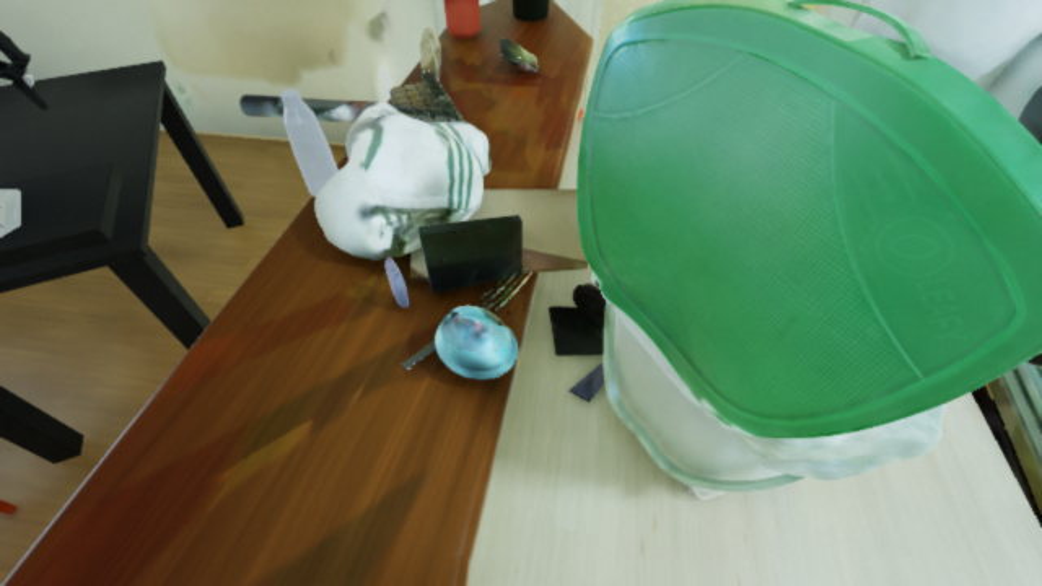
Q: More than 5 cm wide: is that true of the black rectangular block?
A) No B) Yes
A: B)
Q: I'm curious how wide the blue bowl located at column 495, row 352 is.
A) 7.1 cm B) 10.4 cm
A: A)
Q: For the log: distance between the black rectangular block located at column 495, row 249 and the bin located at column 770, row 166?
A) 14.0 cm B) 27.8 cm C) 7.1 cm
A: B)
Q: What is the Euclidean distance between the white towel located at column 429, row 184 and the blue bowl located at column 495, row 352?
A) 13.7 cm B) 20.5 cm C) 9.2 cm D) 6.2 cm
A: B)
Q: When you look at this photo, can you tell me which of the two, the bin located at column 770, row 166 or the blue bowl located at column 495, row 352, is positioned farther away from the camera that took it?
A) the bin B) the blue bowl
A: B)
